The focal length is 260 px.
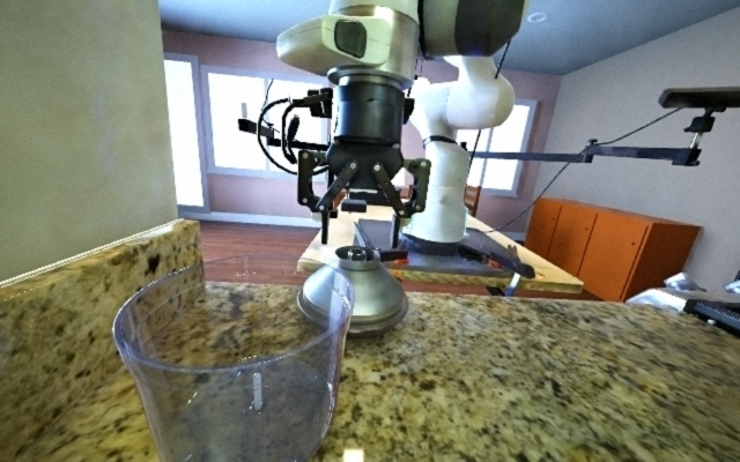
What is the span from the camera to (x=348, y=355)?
0.888 ft

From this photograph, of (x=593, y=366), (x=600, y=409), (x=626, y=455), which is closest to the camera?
(x=626, y=455)

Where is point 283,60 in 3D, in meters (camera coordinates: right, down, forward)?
(-0.073, -0.145, 0.222)

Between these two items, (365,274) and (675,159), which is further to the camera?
(675,159)

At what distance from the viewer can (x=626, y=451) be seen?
0.199 m

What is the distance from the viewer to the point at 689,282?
49.2 cm

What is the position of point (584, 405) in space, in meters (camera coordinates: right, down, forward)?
(0.192, 0.157, 0.235)

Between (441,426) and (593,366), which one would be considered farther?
(593,366)

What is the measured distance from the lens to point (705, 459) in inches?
7.79

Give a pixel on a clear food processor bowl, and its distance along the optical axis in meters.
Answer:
[265, 325], 0.248 meters

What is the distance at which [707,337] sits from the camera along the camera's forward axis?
35.7 cm

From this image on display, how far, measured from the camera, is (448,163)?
633mm

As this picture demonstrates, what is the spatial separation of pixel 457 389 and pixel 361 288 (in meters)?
0.130

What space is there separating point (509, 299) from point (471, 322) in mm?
113

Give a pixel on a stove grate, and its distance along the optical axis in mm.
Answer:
(709, 308), 399 mm

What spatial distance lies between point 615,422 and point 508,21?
37.6cm

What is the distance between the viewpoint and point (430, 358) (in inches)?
10.85

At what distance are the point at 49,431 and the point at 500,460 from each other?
31.2 cm

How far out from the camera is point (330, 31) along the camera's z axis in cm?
18.6
